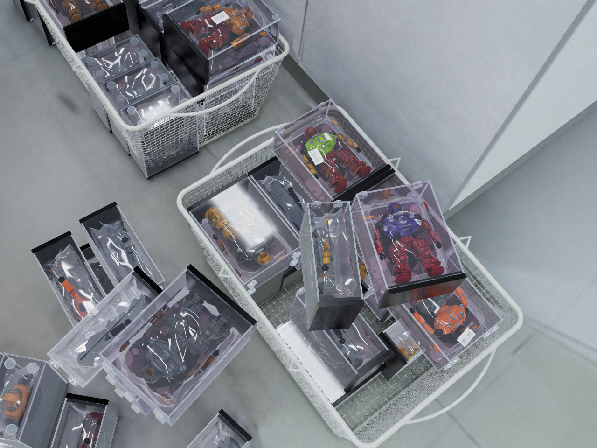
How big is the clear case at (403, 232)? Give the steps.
Physical size ≈ 12.2 cm
Opposite edges: (389, 187), (424, 298)
Size in the image = √((424 - 389)² + (298 - 187)²) = 116 px
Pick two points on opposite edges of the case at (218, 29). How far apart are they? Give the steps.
Physical size ≈ 12.6 cm
Opposite edges: (176, 54), (265, 2)
Size in the image = √((265 - 176)² + (54 - 2)²) = 103 px
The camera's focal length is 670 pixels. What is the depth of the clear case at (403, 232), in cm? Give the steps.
Depth = focal length · physical size / size in the image = 670 · 12.2 / 116 = 70.5 cm
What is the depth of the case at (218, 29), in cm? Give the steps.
Depth = focal length · physical size / size in the image = 670 · 12.6 / 103 = 82.0 cm
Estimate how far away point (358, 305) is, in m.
0.667
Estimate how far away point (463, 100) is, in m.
0.687
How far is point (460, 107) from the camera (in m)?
0.697
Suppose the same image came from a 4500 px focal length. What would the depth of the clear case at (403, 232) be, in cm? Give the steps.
Depth = focal length · physical size / size in the image = 4500 · 12.2 / 116 = 473.3 cm
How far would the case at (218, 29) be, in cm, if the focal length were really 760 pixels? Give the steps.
Depth = focal length · physical size / size in the image = 760 · 12.6 / 103 = 93.0 cm
